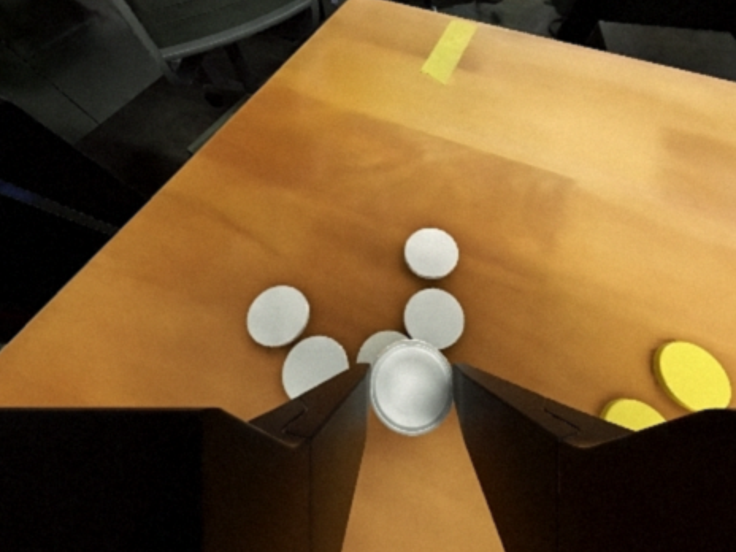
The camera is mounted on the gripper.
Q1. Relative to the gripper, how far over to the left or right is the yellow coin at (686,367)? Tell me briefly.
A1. Looks like 0.124 m to the right.

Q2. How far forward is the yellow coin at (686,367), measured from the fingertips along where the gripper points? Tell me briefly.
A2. 0.029 m along the approach axis.

